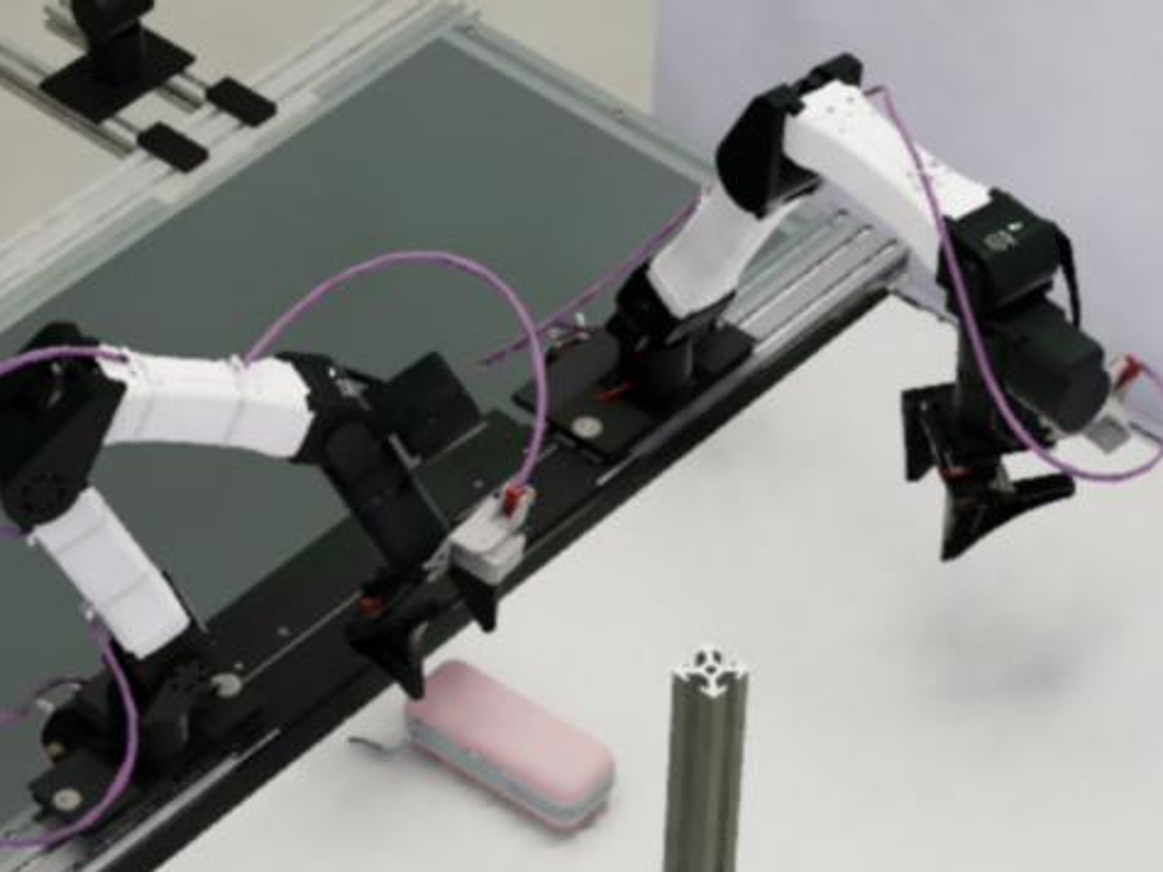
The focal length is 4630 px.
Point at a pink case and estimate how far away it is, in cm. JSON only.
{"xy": [463, 726], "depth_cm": 366.8}
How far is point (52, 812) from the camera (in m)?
3.647
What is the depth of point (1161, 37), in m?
3.796
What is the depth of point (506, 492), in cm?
351.5
